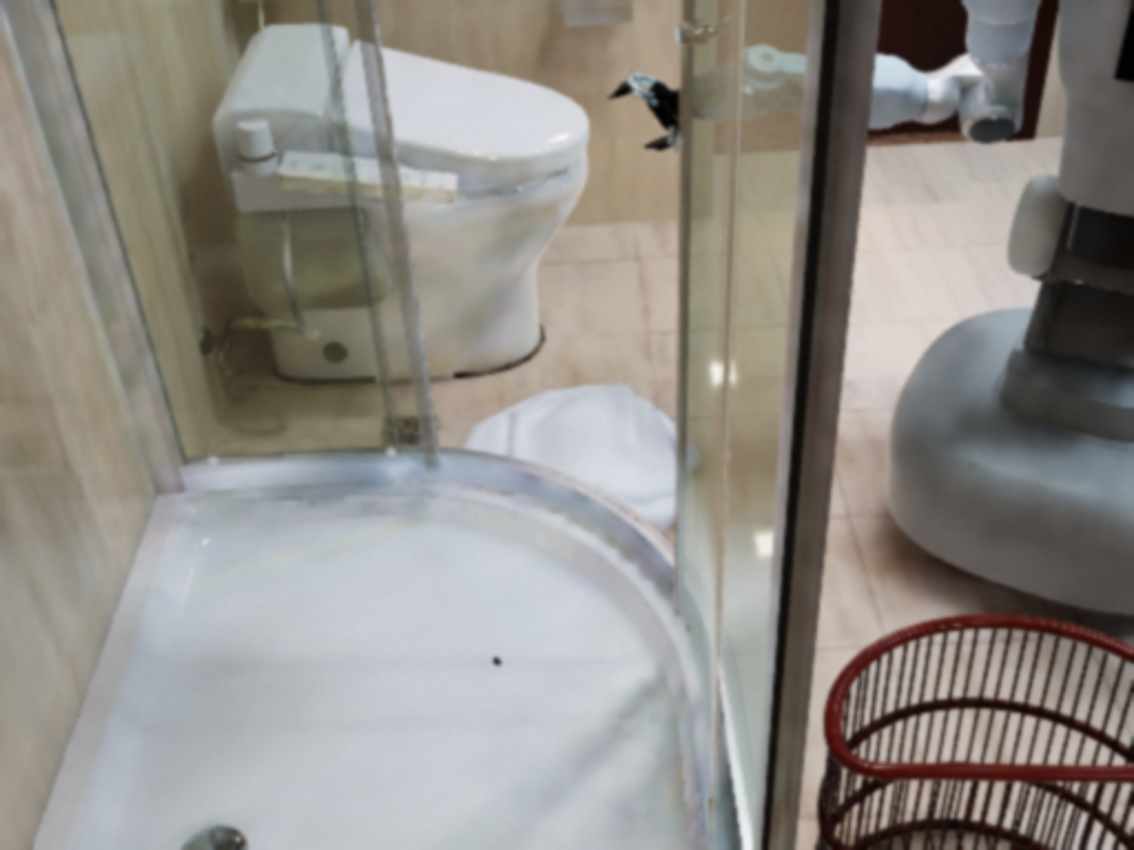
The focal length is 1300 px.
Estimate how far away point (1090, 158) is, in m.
1.648
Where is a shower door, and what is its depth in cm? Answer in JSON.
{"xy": [173, 102], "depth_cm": 171.1}
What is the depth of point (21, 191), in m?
1.670
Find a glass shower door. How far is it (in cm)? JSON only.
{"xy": [712, 54], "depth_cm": 119.2}
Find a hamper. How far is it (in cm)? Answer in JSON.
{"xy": [1119, 775], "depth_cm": 129.3}
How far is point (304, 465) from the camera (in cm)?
211.9
